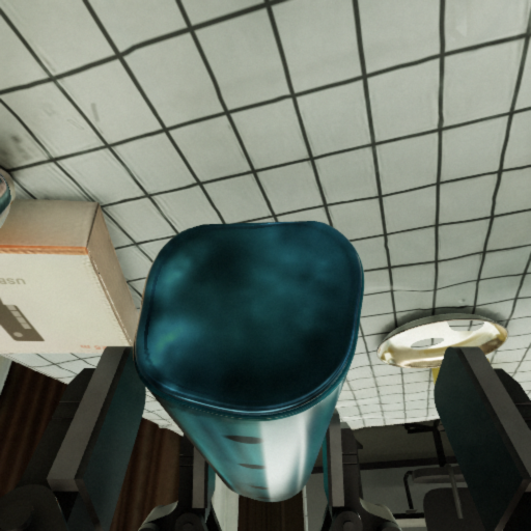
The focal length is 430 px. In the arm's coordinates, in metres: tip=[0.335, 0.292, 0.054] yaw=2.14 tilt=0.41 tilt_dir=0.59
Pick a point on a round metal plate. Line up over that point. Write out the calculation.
Round metal plate: pixel (488, 337)
Where the gripper would land: (286, 283)
Gap right in the picture ≈ 0.244 m
Gap up in the picture ≈ -0.335 m
Picture right, in the arm's axes = (cos(yaw), sin(yaw)) = (cos(2.14), sin(2.14)) = (-0.539, 0.842)
Picture up, in the arm's axes = (-sin(yaw), cos(yaw)) = (-0.842, -0.539)
Move = gap right × picture right + gap up × picture up = 0.244 × (-0.539, 0.842) + (-0.335) × (-0.842, -0.539) = (0.151, 0.386) m
Goal = tip + move = (0.335, 0.292) + (0.151, 0.386) = (0.486, 0.678) m
Length of the move = √(0.151² + 0.386²) = 0.414 m
Already lined up (within 0.02 m)? 0.414 ≥ 0.02, so no
